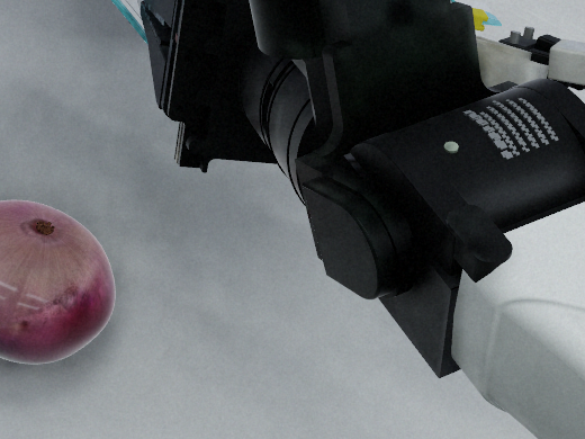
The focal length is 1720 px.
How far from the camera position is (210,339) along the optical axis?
809 millimetres

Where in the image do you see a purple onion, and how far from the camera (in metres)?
(20, 297), 0.726 metres

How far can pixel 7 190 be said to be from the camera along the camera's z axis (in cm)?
82.0

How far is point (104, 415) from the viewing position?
2.570 ft

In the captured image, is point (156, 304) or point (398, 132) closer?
point (398, 132)

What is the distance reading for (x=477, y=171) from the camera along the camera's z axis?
1.623 ft

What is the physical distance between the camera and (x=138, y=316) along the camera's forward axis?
2.646ft

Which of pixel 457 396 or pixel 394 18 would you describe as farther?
pixel 457 396

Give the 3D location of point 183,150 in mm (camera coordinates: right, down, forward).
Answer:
(-42, -27, 665)

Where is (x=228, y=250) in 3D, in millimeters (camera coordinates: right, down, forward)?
(-31, 15, 829)

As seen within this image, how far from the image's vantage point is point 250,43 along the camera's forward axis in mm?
643

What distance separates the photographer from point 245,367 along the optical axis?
0.807 metres

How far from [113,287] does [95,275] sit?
0.059ft

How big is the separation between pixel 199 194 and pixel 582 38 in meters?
0.233

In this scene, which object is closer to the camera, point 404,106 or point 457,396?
point 404,106

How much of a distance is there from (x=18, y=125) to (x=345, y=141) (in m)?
0.337

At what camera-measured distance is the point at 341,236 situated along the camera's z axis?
509mm
